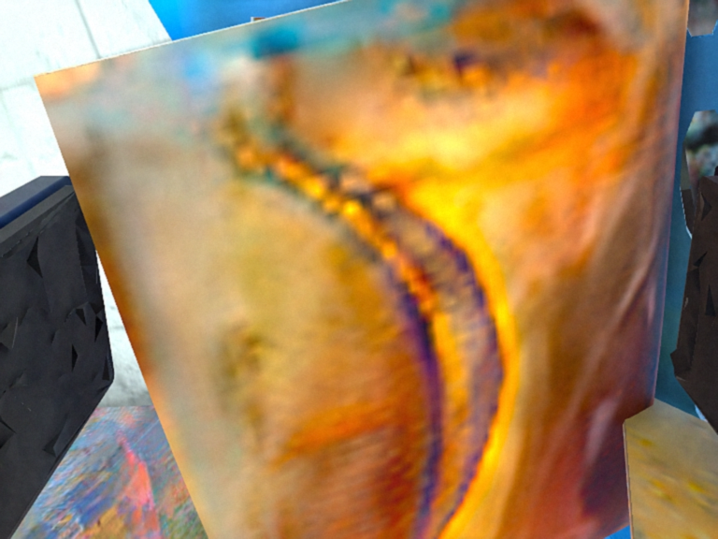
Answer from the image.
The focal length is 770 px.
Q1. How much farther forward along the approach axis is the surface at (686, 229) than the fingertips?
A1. 0.023 metres

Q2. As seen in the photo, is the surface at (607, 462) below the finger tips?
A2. Yes

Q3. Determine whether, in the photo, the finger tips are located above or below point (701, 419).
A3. Above

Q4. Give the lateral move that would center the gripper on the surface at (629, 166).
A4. Right by 0.028 metres

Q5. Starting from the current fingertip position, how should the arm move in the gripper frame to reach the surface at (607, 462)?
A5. Right by 0.034 metres / down by 0.035 metres / forward by 0.015 metres

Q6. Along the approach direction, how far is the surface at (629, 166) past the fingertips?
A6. 0.006 metres

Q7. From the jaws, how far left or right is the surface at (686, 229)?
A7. Right by 0.043 metres

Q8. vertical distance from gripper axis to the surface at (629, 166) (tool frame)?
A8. Up by 0.013 metres

